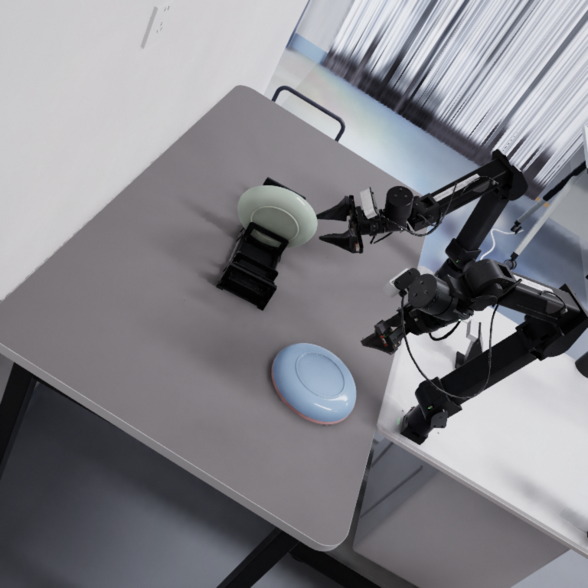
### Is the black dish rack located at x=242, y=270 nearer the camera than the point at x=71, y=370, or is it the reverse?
the point at x=71, y=370

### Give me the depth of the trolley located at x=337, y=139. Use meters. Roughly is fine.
3.1 m

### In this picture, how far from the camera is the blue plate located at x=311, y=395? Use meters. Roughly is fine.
1.4 m

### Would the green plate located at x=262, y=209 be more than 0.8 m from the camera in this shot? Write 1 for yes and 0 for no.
1

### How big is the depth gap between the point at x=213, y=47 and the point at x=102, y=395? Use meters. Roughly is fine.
0.4 m

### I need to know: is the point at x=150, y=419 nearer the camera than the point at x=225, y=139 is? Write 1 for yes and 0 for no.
1

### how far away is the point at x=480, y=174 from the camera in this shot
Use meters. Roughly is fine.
1.6 m

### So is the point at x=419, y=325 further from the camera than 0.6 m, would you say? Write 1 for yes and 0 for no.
1

